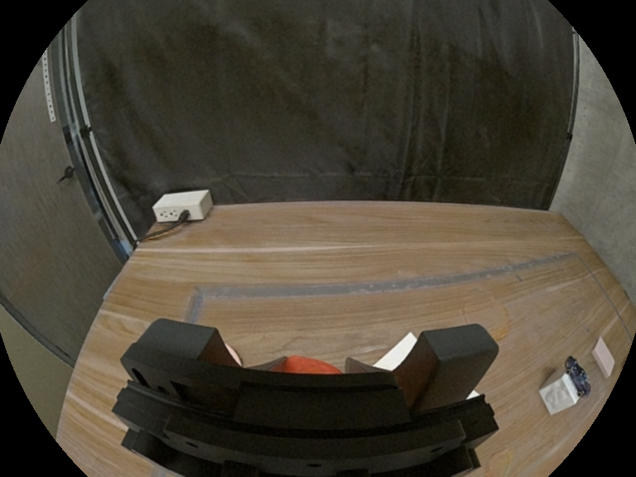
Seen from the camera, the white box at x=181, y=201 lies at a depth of 46.2 centimeters.
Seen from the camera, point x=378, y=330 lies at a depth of 28.8 centimeters.
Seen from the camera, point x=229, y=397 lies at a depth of 3.6 centimeters.
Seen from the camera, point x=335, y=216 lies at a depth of 49.8 centimeters.
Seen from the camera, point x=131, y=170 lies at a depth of 43.1 centimeters.
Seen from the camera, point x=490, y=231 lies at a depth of 46.9 centimeters.
